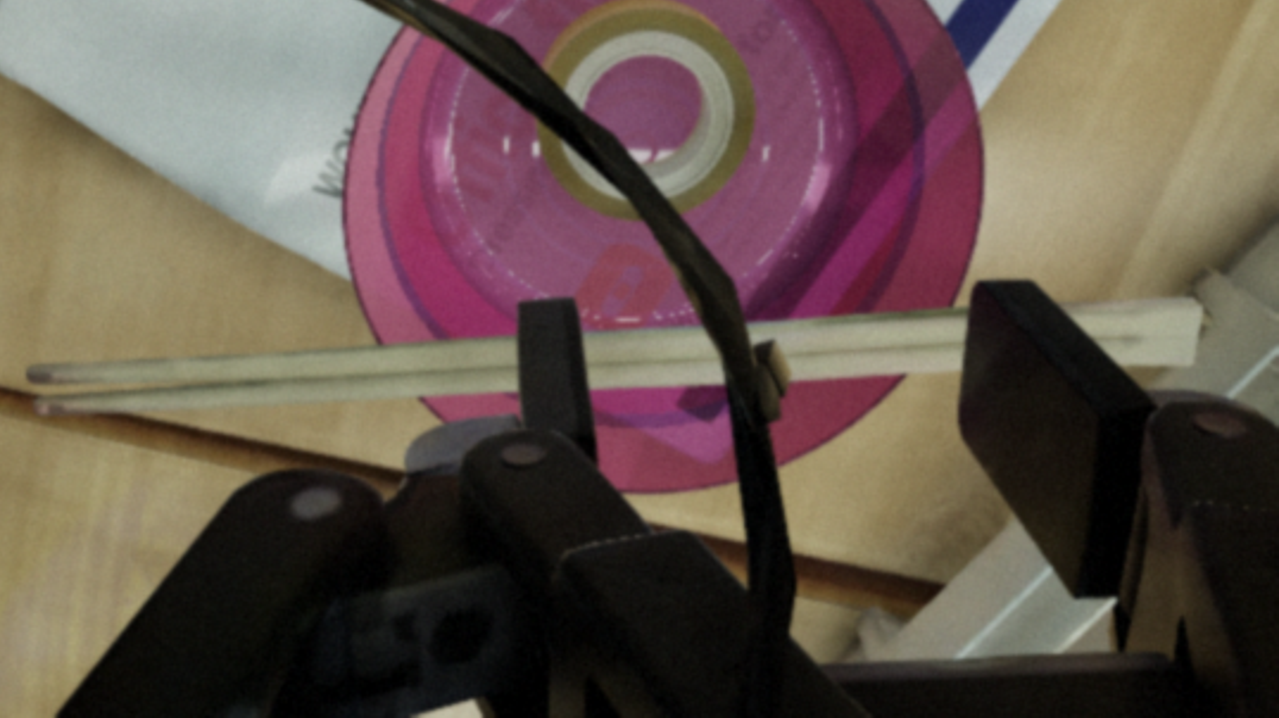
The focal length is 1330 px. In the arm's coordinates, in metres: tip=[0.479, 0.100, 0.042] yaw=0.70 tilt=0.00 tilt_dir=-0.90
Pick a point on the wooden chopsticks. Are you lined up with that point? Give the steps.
Wooden chopsticks: at (476, 374)
Where the gripper would land: (644, 99)
Gap right in the image ≈ -0.038 m
Gap up in the image ≈ -0.040 m
Image right, in the arm's axes = (cos(yaw), sin(yaw)) = (cos(0.70), sin(0.70)) = (0.765, 0.644)
Image up, in the arm's axes = (-sin(yaw), cos(yaw)) = (-0.644, 0.765)
Move = gap right × image right + gap up × image up = -0.038 × (0.765, 0.644) + (-0.040) × (-0.644, 0.765) = (-0.003, -0.055) m
Goal = tip + move = (0.479, 0.100) + (-0.003, -0.055) = (0.476, 0.045) m
Distance to move = √((-0.003)² + (-0.055)²) = 0.055 m
Lined up (within 0.02 m)? 0.055 ≥ 0.02, so no
